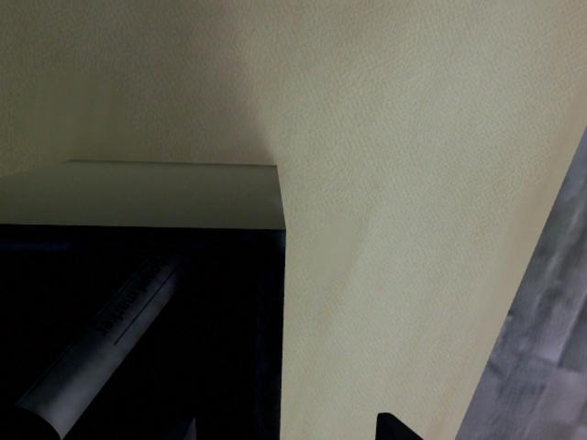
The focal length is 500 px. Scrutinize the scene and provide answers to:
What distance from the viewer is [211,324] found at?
0.234m

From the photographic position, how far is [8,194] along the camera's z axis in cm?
13.3

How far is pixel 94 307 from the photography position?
0.753ft

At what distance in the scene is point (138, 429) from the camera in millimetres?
166

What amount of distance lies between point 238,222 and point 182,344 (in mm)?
134

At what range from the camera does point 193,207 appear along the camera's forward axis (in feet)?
0.407

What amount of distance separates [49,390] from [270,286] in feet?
0.251

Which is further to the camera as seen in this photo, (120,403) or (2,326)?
(120,403)

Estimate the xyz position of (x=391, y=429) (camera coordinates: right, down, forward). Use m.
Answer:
(0.019, 0.040, 0.096)

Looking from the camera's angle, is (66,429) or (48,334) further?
(48,334)

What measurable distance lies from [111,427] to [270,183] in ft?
0.316

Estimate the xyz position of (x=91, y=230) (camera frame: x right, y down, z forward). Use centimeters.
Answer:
(-4.1, 0.2, 10.2)

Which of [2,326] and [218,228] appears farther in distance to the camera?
[2,326]

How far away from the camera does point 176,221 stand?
109 millimetres

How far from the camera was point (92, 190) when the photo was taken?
0.144 m

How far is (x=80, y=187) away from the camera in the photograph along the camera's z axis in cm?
14.8

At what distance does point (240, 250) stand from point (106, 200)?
0.153 feet
